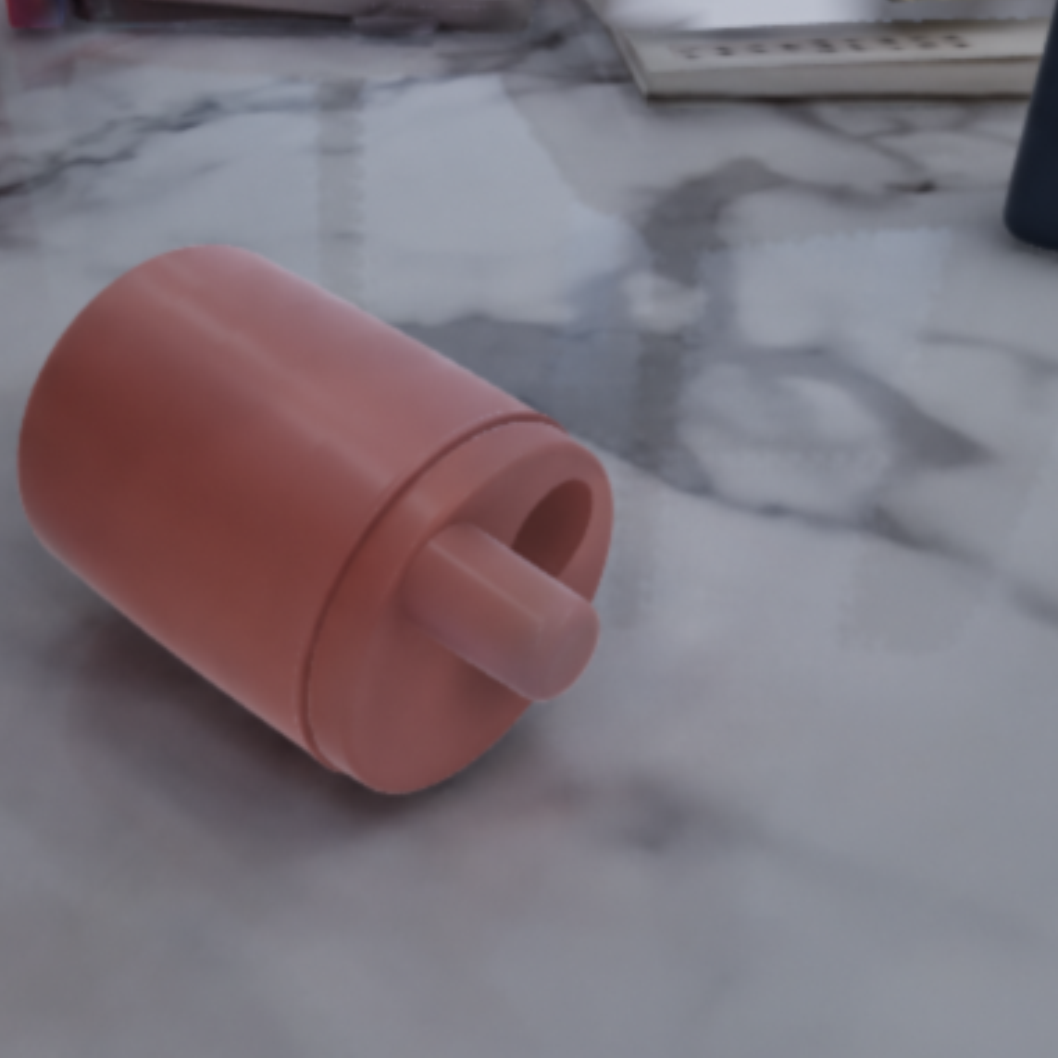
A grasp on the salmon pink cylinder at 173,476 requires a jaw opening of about 5cm.
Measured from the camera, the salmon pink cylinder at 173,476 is 17cm away.
